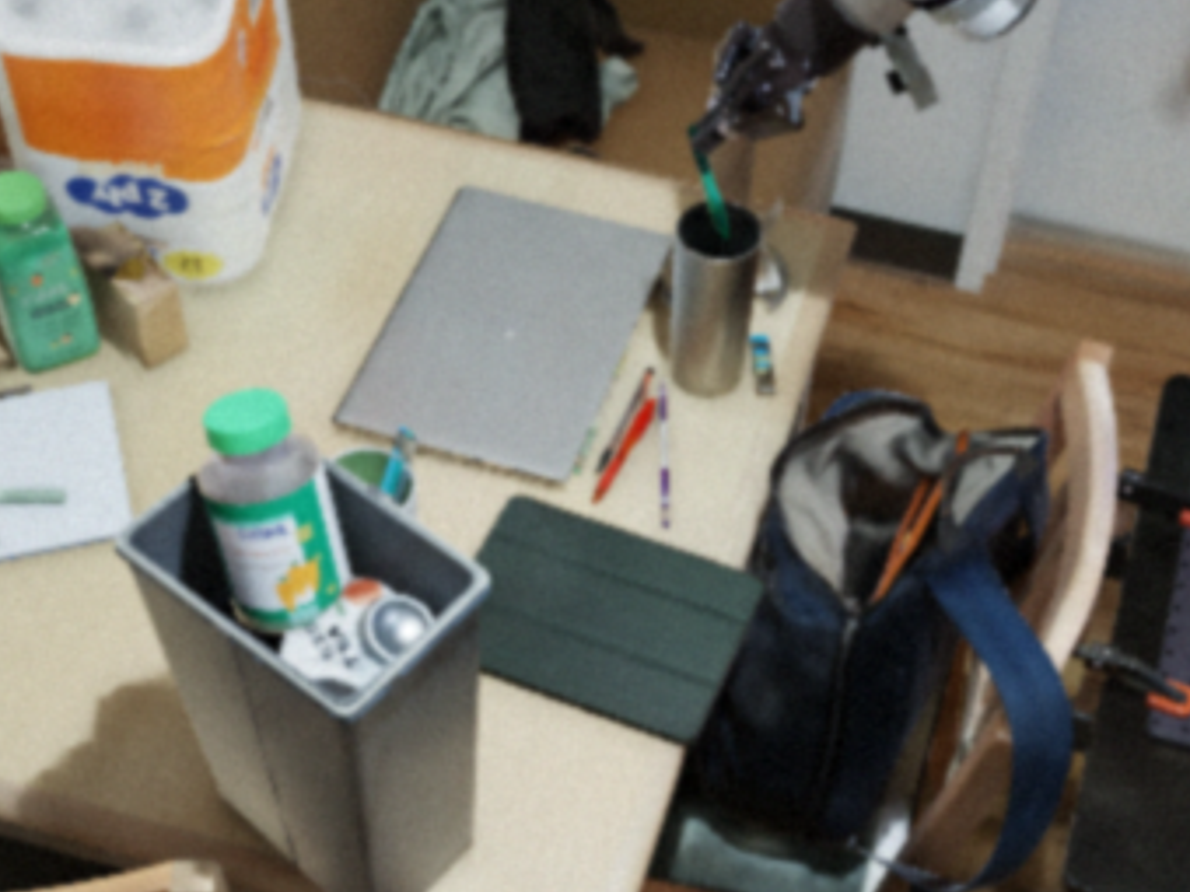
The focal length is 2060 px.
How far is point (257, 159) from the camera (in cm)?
201.6
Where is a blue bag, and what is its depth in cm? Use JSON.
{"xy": [834, 634], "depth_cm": 179.8}
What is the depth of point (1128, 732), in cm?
176.1
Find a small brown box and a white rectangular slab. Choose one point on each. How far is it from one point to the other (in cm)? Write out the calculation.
Small brown box: at (152, 313), depth ≈ 193.5 cm
White rectangular slab: at (57, 477), depth ≈ 188.5 cm
Difference across the image ≈ 17.2 cm
Depth difference = 193.5 - 188.5 = 5.0 cm
Distance = √(difference across the image² + depth difference²) = √(17.2² + 5.0²) = 17.9 cm
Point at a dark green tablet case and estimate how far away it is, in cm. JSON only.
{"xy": [673, 631], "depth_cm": 180.7}
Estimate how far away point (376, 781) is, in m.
1.436
